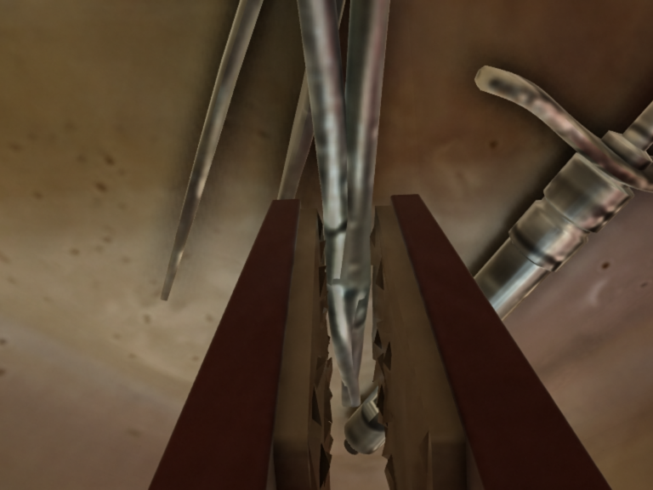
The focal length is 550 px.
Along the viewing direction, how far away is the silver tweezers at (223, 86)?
7.9 centimeters from the camera.
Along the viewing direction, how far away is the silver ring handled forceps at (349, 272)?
6.6 centimeters from the camera.
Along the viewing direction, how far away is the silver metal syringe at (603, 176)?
9.5 centimeters from the camera.
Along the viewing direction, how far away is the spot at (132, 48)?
8.5 centimeters from the camera.
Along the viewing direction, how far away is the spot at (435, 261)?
4.9 centimeters from the camera.
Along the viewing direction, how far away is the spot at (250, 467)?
2.9 centimeters from the camera.
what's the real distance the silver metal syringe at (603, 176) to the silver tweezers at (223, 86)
It's about 6.6 centimeters.
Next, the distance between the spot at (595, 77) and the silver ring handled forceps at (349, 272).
Around 6.2 centimeters, point to point.
